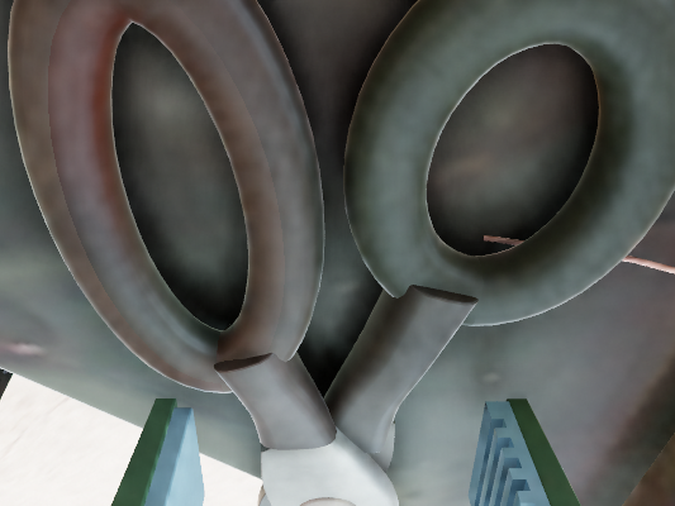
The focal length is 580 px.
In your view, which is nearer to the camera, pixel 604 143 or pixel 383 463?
pixel 604 143

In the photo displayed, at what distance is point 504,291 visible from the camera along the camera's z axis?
81 millimetres

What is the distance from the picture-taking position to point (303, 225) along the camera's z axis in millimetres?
73

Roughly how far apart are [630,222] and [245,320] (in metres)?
0.054

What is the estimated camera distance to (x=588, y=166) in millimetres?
75

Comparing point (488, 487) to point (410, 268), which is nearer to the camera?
point (410, 268)

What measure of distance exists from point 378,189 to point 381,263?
0.012m

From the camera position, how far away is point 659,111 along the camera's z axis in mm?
64

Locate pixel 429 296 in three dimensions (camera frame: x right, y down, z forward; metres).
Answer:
(0.012, 0.006, 0.079)

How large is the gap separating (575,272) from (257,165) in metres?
0.045

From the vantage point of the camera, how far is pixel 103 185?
0.070 metres

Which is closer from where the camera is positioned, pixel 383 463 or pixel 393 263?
pixel 393 263

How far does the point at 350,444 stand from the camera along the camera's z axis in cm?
10.7

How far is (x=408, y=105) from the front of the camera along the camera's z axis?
6.3 centimetres

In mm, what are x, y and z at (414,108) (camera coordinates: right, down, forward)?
(8, -16, 63)

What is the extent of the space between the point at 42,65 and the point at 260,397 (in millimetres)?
56

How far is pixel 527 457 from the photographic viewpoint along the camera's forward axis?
89 mm

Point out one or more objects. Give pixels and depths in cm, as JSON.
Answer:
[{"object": "scissors", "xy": [47, 77], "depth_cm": 6.0}]
